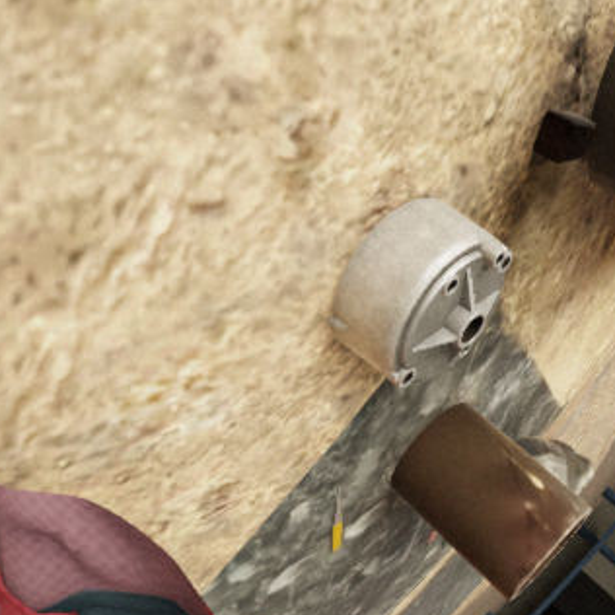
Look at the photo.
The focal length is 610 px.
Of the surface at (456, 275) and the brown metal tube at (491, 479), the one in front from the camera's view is the surface at (456, 275).
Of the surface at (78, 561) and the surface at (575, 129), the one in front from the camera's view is the surface at (78, 561).
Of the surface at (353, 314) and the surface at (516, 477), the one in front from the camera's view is the surface at (353, 314).
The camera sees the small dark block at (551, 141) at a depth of 0.37 m.
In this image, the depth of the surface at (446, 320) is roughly 0.33 m.
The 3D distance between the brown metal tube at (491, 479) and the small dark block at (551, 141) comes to 0.28 m.
